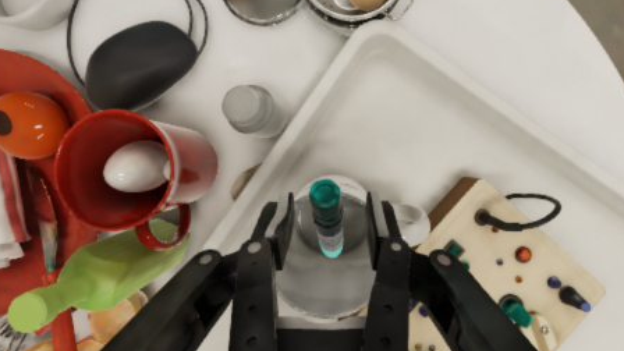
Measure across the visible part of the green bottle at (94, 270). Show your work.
True size ≈ 4.9 cm
Endpoints: (79, 248), (117, 304)
Size in the image = √((117 - 79)² + (304 - 248)²) = 68 px
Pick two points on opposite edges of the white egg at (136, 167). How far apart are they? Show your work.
True size ≈ 4.3 cm
Endpoints: (136, 142), (136, 192)
Size in the image = 192 - 142 = 50 px
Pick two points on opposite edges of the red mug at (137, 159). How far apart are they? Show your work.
True size ≈ 8.5 cm
Endpoints: (112, 231), (152, 121)
Size in the image = √((152 - 112)² + (231 - 121)²) = 117 px
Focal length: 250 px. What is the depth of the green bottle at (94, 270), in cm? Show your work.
Distance from the camera = focal length × true size / size in the image = 250 × 4.9 / 68 = 18.0 cm
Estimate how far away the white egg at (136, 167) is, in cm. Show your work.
Distance from the camera = focal length × true size / size in the image = 250 × 4.3 / 50 = 21.5 cm
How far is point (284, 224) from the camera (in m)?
0.124
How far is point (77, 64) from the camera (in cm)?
27.0
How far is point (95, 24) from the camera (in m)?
0.271
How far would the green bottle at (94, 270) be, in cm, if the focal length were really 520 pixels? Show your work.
Distance from the camera = focal length × true size / size in the image = 520 × 4.9 / 68 = 37.5 cm
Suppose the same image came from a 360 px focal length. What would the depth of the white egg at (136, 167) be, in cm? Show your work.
Distance from the camera = focal length × true size / size in the image = 360 × 4.3 / 50 = 31.0 cm
